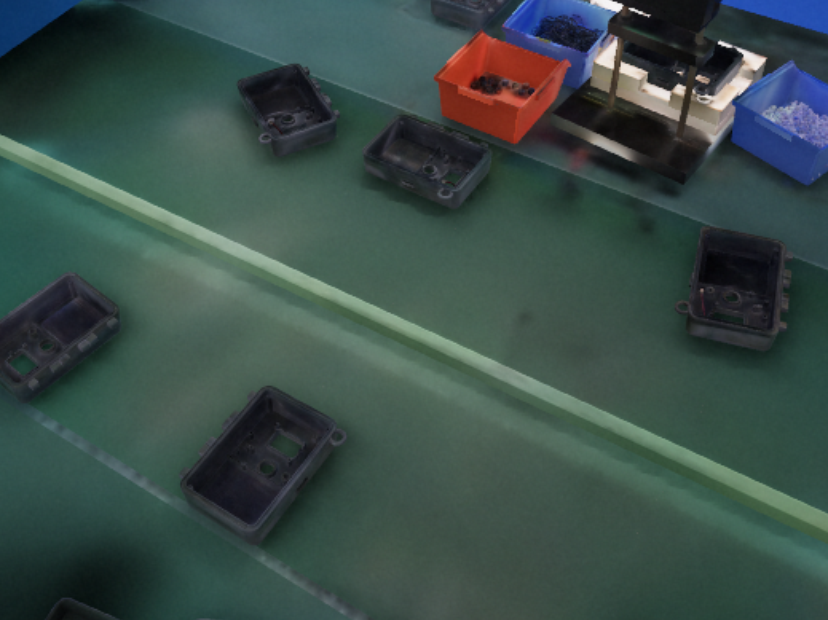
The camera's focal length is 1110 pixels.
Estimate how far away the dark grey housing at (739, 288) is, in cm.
111.0
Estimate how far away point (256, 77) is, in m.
1.479
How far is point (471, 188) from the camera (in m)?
1.334
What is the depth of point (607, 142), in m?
1.380
